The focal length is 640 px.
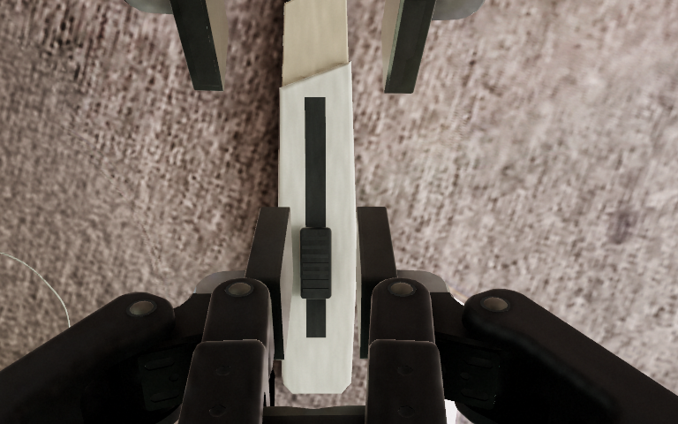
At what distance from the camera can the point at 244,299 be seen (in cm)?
12.7

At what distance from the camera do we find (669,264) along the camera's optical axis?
0.235 m

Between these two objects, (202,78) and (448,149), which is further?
(448,149)

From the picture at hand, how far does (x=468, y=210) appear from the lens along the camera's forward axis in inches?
9.13

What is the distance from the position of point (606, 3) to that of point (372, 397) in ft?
0.592

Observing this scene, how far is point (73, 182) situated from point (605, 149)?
190 mm

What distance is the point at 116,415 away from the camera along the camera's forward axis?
130 mm

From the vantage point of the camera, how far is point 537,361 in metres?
0.112

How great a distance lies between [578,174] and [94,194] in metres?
0.174

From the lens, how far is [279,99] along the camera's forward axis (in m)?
0.215

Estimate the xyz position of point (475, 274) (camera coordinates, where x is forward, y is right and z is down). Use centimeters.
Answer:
(23.6, 5.0, 2.3)

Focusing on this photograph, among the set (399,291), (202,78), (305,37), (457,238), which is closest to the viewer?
(399,291)

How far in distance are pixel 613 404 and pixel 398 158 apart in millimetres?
138

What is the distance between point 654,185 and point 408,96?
9.5cm

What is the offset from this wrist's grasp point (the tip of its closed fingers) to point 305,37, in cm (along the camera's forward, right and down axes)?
(3.7, -0.7, -6.7)

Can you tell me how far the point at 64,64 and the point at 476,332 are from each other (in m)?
0.174

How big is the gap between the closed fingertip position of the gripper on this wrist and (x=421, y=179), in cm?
6.6

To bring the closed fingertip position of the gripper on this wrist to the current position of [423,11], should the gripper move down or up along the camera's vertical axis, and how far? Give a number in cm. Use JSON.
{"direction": "up", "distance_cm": 5.4}

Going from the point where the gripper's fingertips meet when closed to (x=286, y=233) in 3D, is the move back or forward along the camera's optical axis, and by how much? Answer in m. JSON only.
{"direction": "back", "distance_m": 0.018}

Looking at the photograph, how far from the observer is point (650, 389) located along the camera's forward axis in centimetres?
10.2

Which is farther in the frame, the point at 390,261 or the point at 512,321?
the point at 390,261

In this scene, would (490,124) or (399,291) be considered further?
(490,124)

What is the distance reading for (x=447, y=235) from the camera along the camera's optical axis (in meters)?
0.233

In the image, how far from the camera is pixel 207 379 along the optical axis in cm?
10.0

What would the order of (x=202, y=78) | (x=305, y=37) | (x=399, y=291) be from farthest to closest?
(x=305, y=37) → (x=202, y=78) → (x=399, y=291)

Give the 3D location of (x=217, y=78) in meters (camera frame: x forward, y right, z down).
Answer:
(0.165, -0.031, -0.035)

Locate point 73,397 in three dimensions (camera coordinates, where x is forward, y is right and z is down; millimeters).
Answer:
(109, -45, 32)
